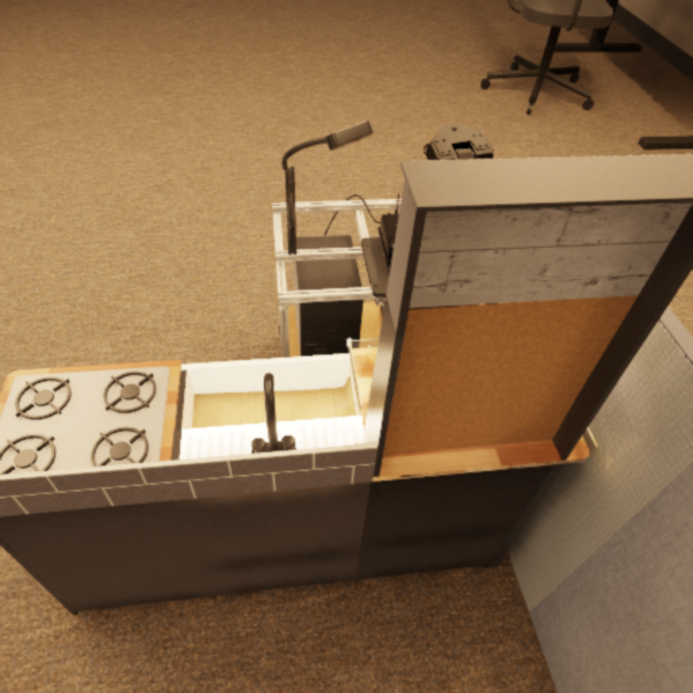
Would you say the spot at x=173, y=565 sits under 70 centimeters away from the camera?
No
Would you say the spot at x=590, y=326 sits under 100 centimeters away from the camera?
Yes
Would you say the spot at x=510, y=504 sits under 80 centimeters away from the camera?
No
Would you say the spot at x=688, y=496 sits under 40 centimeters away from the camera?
No
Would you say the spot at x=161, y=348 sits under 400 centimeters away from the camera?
Yes
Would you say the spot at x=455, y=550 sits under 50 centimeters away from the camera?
No
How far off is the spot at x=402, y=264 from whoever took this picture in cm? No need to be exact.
About 60 centimeters
